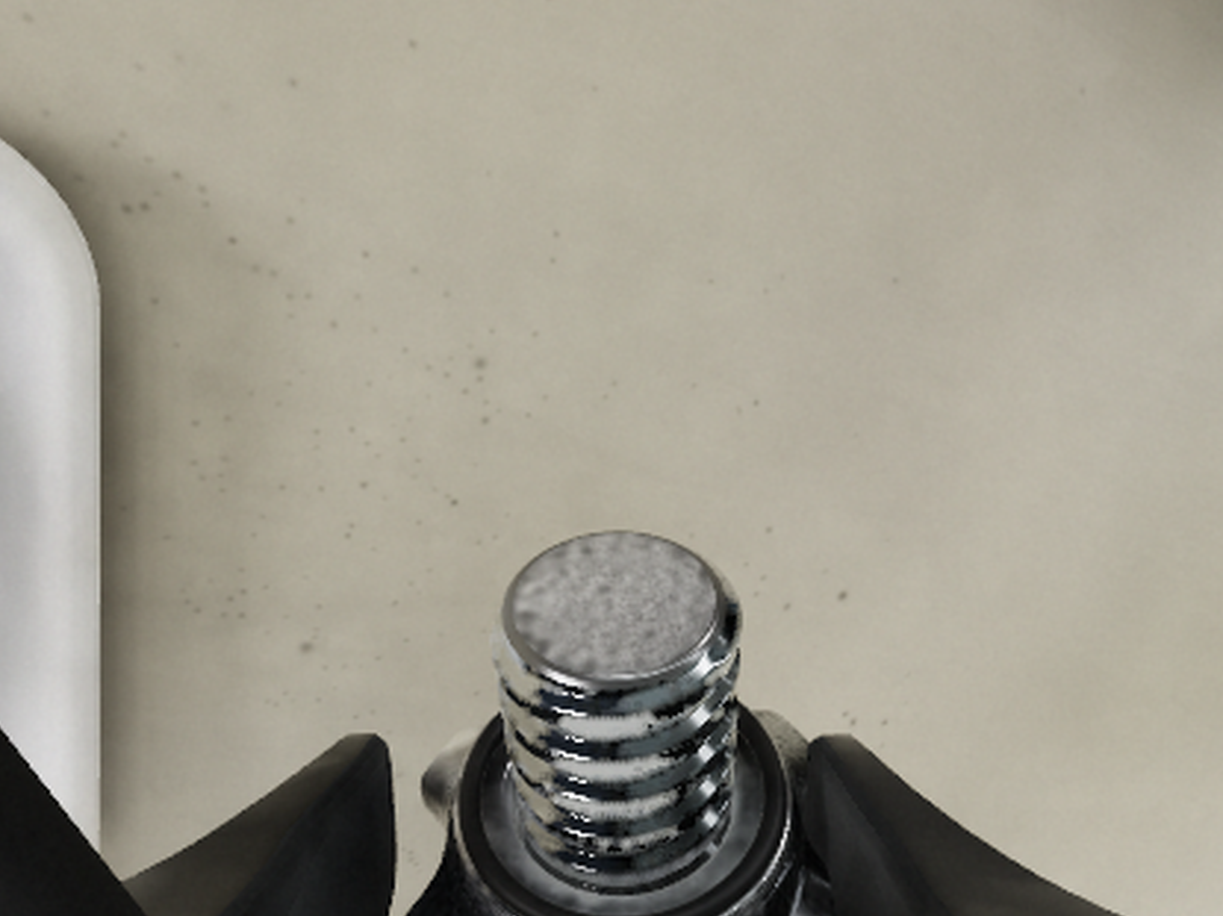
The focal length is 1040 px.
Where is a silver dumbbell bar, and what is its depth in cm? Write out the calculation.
Location: (635, 793)
Edges: (501, 712), (736, 712)
Size in pixels = 736 - 501 = 235 px
True size ≈ 2.4 cm
Depth = focal length × true size / size in pixels = 1040 × 2.4 / 235 = 10.6 cm
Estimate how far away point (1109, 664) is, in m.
0.425
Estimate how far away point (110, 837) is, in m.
0.251
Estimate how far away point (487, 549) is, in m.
0.266
